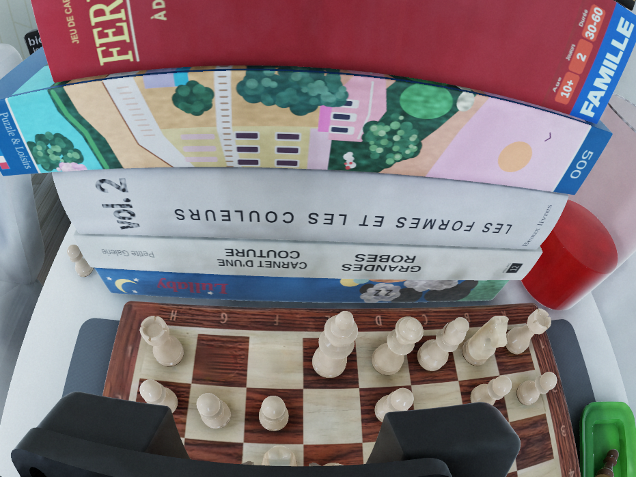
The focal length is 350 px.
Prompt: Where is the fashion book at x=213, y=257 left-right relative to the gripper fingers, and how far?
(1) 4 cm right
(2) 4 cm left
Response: 2

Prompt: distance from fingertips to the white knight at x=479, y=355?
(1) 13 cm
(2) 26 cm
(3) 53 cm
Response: 1

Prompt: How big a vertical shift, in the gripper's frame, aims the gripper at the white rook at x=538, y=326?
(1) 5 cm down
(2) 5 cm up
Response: 2

